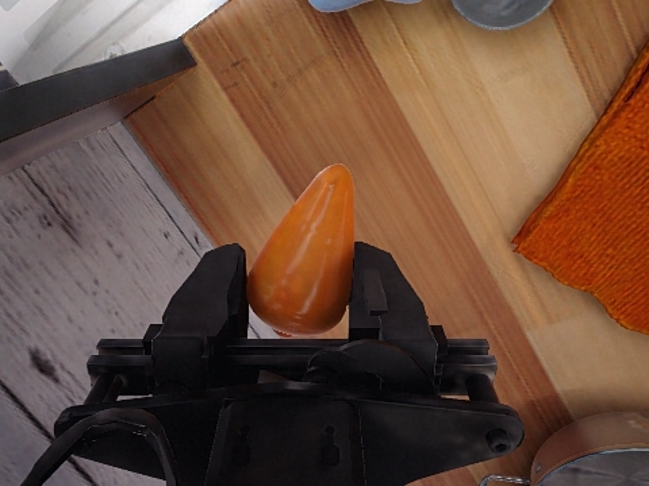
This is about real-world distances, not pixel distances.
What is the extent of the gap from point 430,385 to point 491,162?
0.117 m

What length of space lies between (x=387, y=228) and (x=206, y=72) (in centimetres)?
9.9

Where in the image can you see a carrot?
(288, 294)

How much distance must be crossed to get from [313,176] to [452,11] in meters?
0.083

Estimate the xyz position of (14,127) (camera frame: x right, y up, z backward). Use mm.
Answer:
(-81, 30, -144)

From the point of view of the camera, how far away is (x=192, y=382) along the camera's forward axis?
0.424ft

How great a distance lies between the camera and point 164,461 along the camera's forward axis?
0.087m

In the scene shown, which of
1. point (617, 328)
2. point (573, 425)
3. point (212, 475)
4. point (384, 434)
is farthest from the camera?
point (573, 425)

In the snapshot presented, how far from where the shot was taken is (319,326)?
0.163m

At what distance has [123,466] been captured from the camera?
12.2 centimetres

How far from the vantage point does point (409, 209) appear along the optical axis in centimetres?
23.2

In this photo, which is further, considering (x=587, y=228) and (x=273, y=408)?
(x=587, y=228)

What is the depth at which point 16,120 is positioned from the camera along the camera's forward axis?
145 millimetres

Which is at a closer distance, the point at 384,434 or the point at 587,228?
the point at 384,434

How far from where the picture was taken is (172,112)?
0.237 meters

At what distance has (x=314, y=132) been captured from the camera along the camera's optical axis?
22.6 centimetres

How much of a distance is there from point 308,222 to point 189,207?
114 millimetres

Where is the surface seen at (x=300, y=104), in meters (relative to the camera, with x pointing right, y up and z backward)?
(-0.009, 0.055, -0.222)
